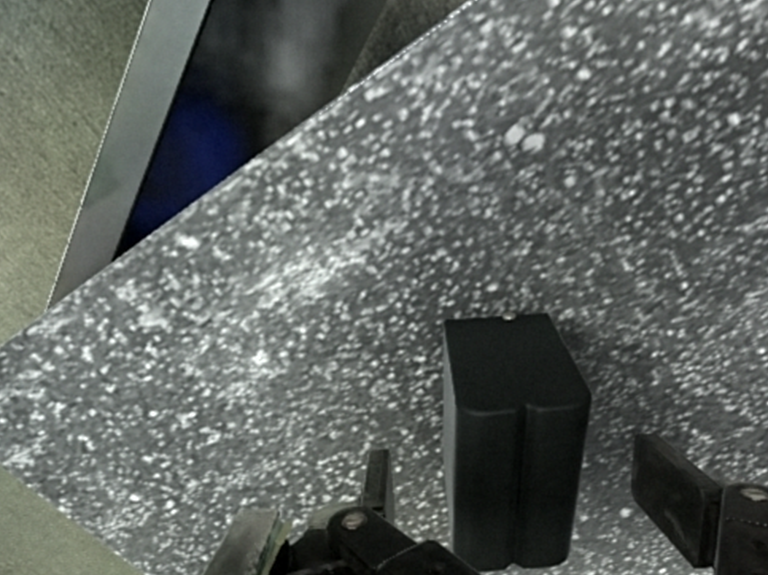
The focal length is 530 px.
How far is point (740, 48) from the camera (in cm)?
16.8
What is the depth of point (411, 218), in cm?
18.9
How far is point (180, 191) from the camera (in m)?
0.265
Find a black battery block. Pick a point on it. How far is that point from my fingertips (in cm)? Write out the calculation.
Where the fingertips would meet: at (508, 459), depth: about 17.1 cm
Black battery block: at (508, 478), depth: about 16.5 cm
Forward = object depth - fingertip depth = 16.5 - 17.1 = -0.6 cm
Right of the fingertips: about -0.1 cm
Down from the fingertips: about 0.5 cm
Straight-line distance = sqrt(forward^2 + right^2 + down^2) = sqrt((-0.6)^2 + (-0.1)^2 + 0.5^2) = 0.8 cm
